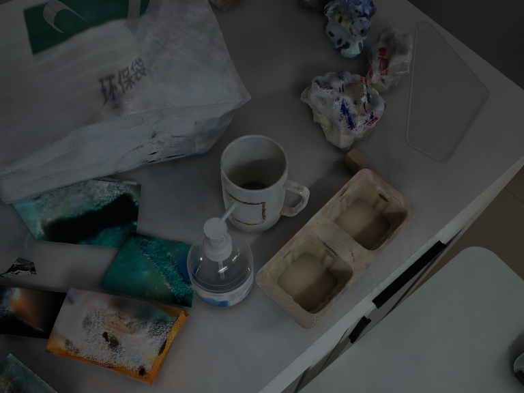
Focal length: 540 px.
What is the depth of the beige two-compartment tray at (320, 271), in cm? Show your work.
Actual size ≈ 9.2 cm
Edges: (309, 220), (364, 271)
Size in pixels = √((364 - 309)² + (271 - 220)²) = 75 px
Depth = focal length · actual size / size in pixels = 540 · 9.2 / 75 = 66.2 cm
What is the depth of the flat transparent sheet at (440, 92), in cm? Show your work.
Actual size ≈ 11.9 cm
Edges: (409, 89), (489, 97)
Size in pixels = √((489 - 409)² + (97 - 89)²) = 80 px
Depth = focal length · actual size / size in pixels = 540 · 11.9 / 80 = 80.3 cm
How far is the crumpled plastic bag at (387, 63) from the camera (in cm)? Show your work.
Actual size ≈ 10.1 cm
Edges: (382, 95), (394, 27)
Size in pixels = √((394 - 382)² + (95 - 27)²) = 69 px
Depth = focal length · actual size / size in pixels = 540 · 10.1 / 69 = 79.0 cm
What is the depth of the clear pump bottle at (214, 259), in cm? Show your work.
Actual size ≈ 7.6 cm
Edges: (186, 268), (251, 248)
Size in pixels = √((251 - 186)² + (268 - 248)²) = 68 px
Depth = focal length · actual size / size in pixels = 540 · 7.6 / 68 = 60.4 cm
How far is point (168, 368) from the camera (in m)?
0.643
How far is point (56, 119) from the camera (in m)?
0.569
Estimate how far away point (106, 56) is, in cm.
61.6
